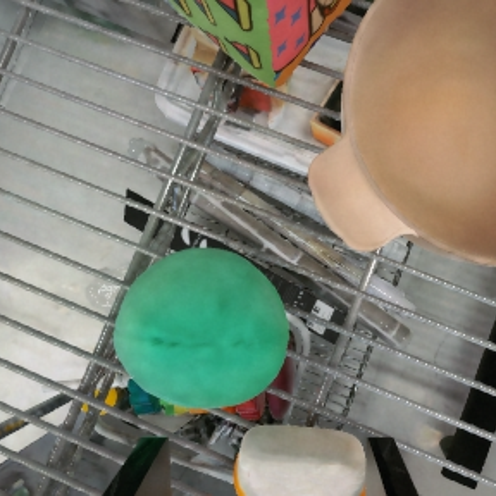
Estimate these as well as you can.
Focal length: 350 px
Jaw opening for the green ball?
A. 0.421 metres B. 0.226 metres C. 0.122 metres D. 0.065 metres
Answer: D
